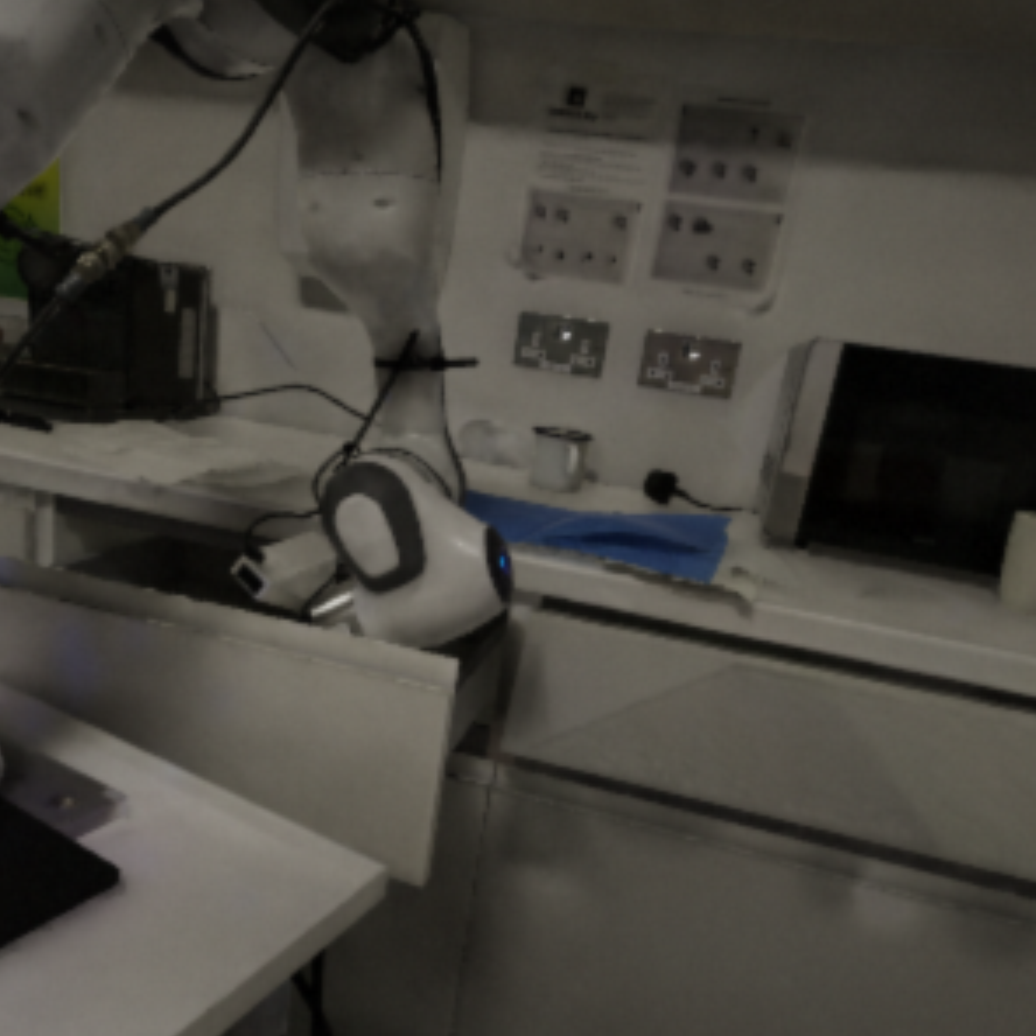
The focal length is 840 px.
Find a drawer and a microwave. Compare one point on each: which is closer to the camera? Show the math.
Drawer: pixel (614, 722), depth: about 87.9 cm
Microwave: pixel (855, 477), depth: about 100.6 cm
Compare the depths: 87.9 < 100.6
Closer to the camera: drawer
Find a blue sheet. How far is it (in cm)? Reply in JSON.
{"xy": [705, 540], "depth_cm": 94.4}
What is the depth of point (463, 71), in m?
1.270
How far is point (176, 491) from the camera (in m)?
0.934
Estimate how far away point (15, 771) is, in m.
0.595
